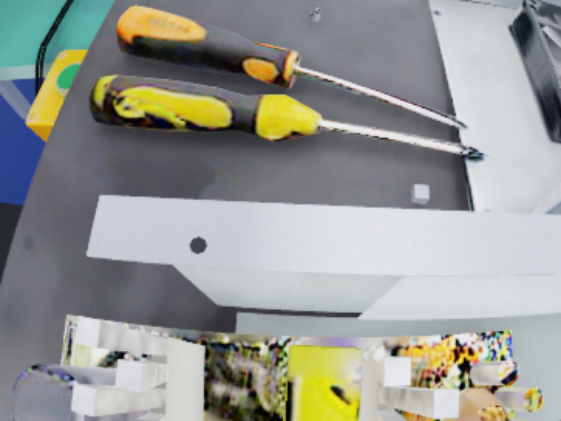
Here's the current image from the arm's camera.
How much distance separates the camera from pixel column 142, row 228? 0.05 m.
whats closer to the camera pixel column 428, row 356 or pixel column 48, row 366 Pixel column 48, row 366.
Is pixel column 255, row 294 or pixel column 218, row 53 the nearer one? Pixel column 255, row 294.
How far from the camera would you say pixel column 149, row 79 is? 0.15 m.
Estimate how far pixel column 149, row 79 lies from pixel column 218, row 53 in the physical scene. 0.03 m.
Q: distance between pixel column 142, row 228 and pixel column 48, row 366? 0.05 m.
